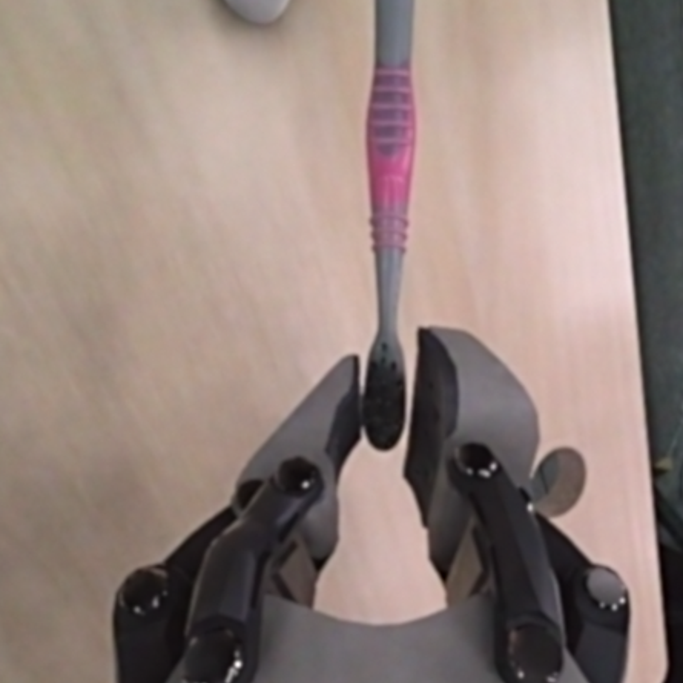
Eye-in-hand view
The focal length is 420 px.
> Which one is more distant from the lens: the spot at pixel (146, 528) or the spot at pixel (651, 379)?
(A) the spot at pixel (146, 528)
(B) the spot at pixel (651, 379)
B
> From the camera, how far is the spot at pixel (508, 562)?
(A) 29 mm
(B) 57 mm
B
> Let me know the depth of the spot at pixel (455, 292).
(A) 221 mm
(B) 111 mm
A
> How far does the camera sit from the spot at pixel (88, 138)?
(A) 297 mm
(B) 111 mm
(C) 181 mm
C
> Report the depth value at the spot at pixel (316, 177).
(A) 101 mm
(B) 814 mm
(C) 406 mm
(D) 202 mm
D
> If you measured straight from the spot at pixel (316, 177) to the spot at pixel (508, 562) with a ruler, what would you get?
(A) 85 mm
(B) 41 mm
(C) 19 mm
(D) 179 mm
D
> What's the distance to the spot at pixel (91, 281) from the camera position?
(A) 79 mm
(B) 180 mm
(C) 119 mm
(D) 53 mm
B
